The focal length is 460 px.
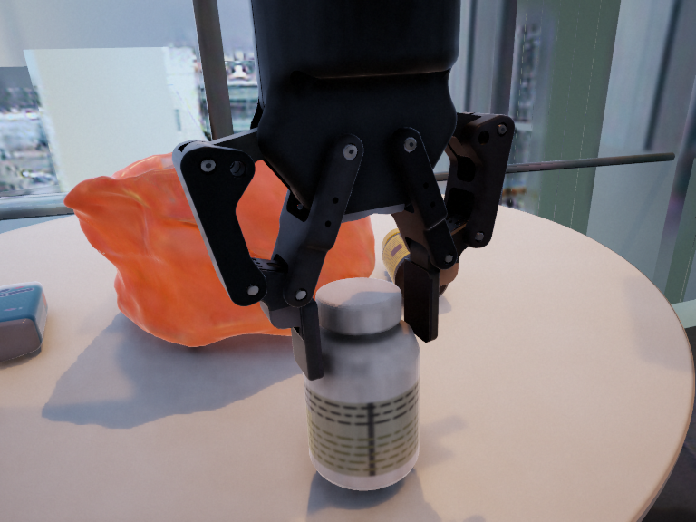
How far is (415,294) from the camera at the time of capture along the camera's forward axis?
0.22 m

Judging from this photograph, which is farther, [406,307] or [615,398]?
[615,398]

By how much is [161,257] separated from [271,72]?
22.5 centimetres

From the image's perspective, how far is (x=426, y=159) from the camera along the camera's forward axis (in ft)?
0.59

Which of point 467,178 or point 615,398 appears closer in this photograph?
point 467,178

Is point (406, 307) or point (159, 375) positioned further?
point (159, 375)

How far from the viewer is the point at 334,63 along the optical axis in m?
0.14

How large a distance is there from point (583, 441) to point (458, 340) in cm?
12.5

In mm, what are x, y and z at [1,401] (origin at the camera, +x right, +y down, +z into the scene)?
(-244, 99, 326)

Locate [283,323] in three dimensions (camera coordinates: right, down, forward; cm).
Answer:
(-2.6, 2.5, 18.6)

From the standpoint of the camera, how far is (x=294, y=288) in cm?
17.7

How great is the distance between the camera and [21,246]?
66.5 centimetres

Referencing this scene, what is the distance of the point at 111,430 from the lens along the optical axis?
29.3 cm

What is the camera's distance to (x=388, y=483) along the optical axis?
0.22m

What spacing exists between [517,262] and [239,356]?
0.33m

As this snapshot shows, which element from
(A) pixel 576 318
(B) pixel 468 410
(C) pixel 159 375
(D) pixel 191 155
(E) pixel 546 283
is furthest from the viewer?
(E) pixel 546 283

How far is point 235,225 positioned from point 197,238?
0.580 ft

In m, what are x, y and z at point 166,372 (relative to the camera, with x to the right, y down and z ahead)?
(-0.137, 0.085, 0.350)

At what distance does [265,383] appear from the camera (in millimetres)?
332

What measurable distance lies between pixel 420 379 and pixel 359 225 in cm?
12.9

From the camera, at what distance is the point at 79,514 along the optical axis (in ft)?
0.77

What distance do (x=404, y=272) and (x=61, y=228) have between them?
71.7cm

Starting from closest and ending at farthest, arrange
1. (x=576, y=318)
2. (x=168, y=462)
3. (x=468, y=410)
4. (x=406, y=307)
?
(x=406, y=307), (x=168, y=462), (x=468, y=410), (x=576, y=318)
